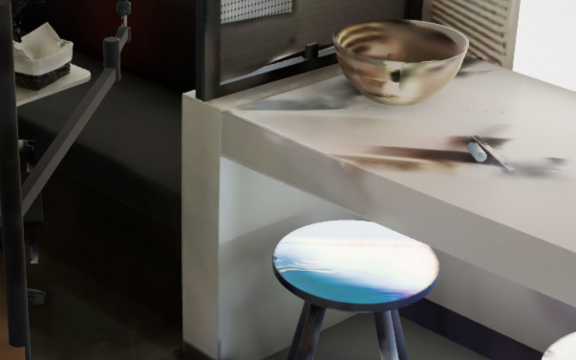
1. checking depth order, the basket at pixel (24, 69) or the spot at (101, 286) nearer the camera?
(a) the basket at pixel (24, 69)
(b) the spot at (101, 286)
a
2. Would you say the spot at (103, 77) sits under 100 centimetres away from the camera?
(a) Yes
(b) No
b
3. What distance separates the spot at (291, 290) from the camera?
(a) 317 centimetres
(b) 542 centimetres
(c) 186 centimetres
a
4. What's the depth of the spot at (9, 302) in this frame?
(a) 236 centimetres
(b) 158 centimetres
a
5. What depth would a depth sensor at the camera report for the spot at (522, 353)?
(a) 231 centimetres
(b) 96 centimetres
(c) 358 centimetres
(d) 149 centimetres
c
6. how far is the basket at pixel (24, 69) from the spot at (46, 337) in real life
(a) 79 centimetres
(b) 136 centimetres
a
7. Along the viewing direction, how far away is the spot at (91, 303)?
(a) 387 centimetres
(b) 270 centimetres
a
